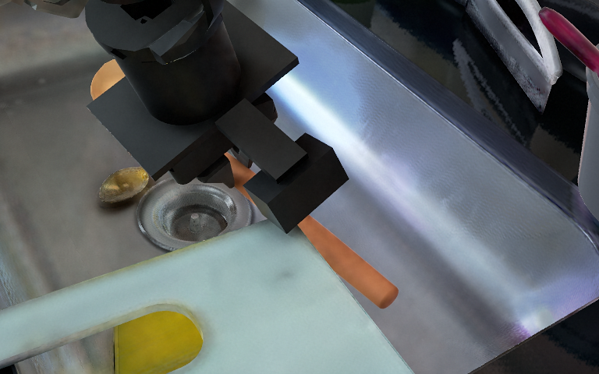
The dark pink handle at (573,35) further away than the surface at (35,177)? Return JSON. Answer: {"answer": false}
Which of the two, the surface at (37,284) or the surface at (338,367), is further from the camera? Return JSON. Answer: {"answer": "surface at (37,284)"}
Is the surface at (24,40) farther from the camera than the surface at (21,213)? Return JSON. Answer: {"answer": true}
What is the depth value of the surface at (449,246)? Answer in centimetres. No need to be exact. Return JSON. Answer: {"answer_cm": 50}
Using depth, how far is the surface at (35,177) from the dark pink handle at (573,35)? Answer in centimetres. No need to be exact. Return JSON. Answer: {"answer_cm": 41}
